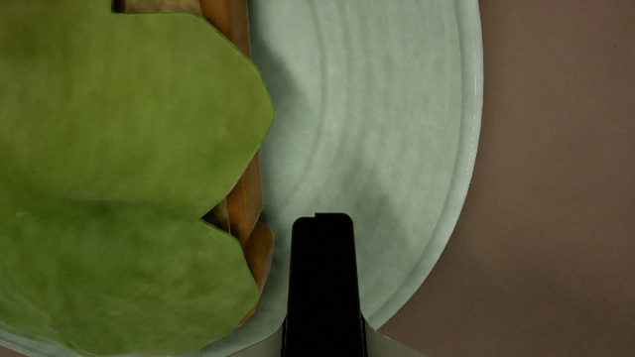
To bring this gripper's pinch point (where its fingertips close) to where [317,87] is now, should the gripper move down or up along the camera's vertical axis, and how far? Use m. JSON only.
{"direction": "up", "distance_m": 0.035}

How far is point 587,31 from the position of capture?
11.3cm

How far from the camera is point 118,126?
0.109 m

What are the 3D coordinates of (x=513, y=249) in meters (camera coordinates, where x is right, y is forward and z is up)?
(0.054, 0.149, -0.019)

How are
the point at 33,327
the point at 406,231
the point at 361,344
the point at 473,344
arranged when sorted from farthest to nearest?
the point at 473,344 → the point at 33,327 → the point at 406,231 → the point at 361,344

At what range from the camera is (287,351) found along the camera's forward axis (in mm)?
69

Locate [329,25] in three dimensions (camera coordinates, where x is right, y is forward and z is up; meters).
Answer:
(0.003, 0.119, 0.033)

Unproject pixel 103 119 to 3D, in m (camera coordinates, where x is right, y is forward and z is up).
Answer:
(-0.043, 0.109, 0.012)

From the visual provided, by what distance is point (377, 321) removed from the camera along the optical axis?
0.437 ft

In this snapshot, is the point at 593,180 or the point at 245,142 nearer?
the point at 245,142

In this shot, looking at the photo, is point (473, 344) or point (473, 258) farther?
point (473, 344)

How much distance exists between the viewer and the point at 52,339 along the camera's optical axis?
15.0 cm

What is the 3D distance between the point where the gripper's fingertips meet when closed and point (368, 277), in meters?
0.042

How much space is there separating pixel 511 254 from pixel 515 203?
1.8cm

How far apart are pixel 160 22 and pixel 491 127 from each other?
3.07 inches

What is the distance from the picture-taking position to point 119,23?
0.101m

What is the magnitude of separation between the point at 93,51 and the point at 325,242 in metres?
0.060

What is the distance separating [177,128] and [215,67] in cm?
1.5

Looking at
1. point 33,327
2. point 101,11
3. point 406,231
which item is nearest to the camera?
point 101,11

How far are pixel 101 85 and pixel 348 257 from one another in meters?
0.062

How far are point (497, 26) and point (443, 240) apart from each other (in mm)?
47

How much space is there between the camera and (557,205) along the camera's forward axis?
13.8cm

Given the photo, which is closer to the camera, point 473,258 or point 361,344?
point 361,344

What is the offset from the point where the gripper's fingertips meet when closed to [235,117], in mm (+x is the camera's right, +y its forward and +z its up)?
(-17, 10, 26)

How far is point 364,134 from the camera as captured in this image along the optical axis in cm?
12.9

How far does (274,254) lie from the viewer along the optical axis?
0.160 m

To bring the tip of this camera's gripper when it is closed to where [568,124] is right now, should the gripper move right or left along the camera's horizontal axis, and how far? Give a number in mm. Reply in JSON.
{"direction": "right", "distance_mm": 57}
